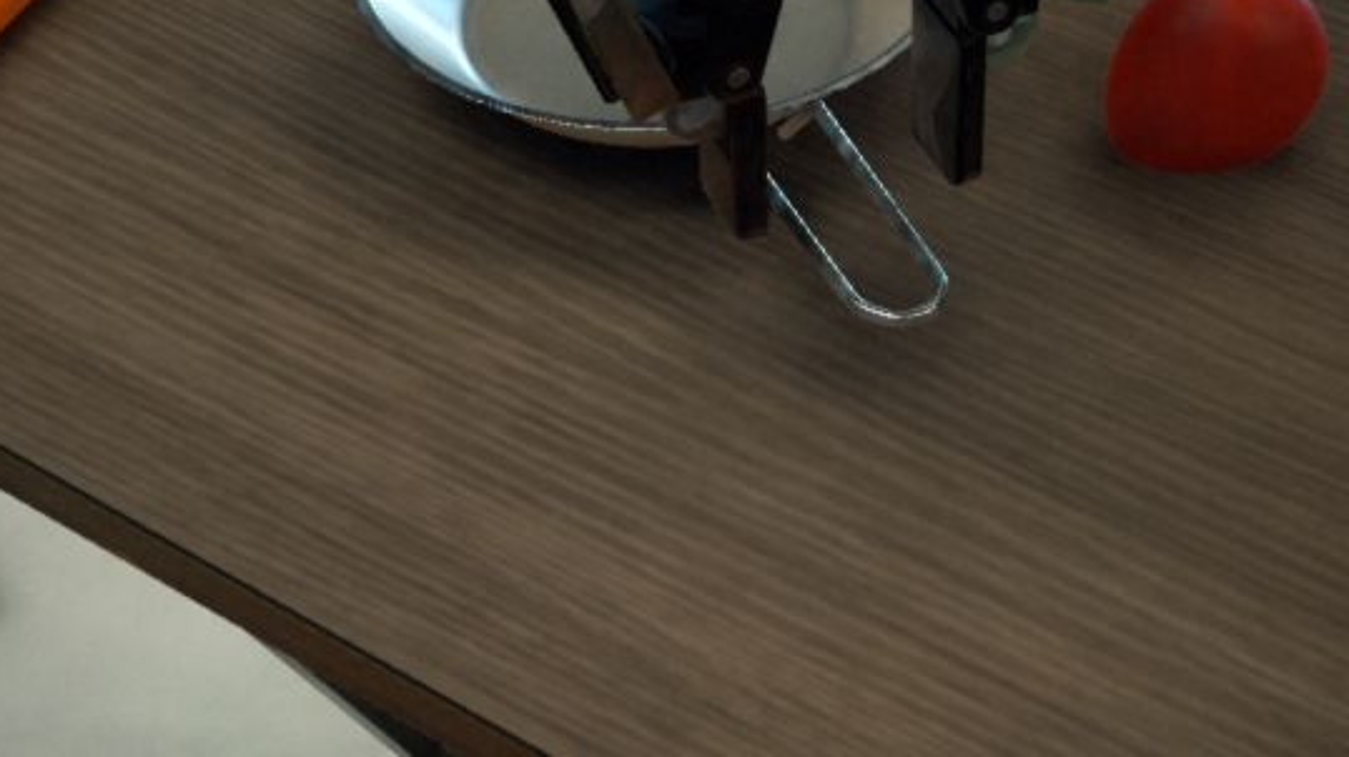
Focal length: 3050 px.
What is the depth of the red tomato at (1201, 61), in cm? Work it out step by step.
Actual span ≈ 4.3 cm
Opposite edges: (1142, 2), (1285, 145)
Span in pixels = sqrt((1285 - 1142)^2 + (145 - 2)^2) = 202 px
Distance = focal length * actual span / span in pixels = 3050 * 4.3 / 202 = 64.9 cm
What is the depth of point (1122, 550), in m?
0.57
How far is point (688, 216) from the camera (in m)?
0.65
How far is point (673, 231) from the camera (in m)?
0.64
